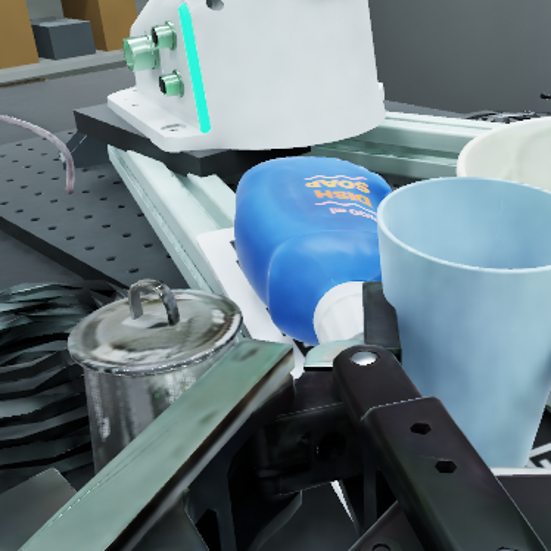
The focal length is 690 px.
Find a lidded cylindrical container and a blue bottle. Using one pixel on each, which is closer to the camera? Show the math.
Lidded cylindrical container: pixel (176, 324), depth ≈ 22.7 cm
Blue bottle: pixel (317, 201), depth ≈ 25.4 cm
Depths: 22.7 < 25.4
Answer: lidded cylindrical container
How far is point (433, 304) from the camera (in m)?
0.142
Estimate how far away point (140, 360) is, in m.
0.211
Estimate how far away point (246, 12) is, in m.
0.402
